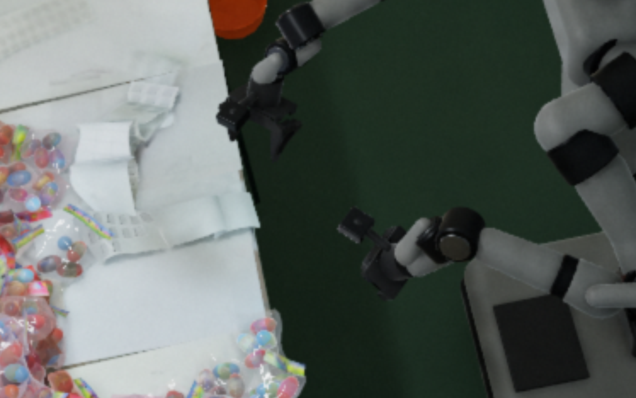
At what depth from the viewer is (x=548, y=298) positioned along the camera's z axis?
320.7 centimetres

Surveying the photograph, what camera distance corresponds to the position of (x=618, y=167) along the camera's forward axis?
2.218 meters

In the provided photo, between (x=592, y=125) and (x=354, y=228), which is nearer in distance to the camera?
(x=592, y=125)

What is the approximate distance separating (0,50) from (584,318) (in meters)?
1.272

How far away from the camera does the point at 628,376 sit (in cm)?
310.0

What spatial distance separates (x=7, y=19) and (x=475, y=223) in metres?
1.210

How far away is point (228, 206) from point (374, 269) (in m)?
0.439

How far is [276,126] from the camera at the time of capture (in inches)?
102.72

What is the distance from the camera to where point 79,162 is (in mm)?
2819

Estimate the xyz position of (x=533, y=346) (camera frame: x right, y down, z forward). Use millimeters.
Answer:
(429, 293, 3152)

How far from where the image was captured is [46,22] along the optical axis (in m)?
3.061

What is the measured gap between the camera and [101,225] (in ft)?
8.965

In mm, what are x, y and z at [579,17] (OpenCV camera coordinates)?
(369, -256, 2245)

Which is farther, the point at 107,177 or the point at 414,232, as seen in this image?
the point at 107,177

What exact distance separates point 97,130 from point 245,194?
11.46 inches

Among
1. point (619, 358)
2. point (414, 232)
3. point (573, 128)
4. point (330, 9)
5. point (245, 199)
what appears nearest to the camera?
point (573, 128)

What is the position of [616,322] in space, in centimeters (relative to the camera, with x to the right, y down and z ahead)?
(59.7, 24.7, 316.7)

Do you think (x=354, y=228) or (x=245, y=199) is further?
(x=245, y=199)

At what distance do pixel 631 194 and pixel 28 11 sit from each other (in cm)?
137.3

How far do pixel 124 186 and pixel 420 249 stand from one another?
688 millimetres

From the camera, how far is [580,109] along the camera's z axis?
2205mm

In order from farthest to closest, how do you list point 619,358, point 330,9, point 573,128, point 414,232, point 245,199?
point 619,358 → point 245,199 → point 330,9 → point 414,232 → point 573,128

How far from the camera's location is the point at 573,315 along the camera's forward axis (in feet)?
10.455
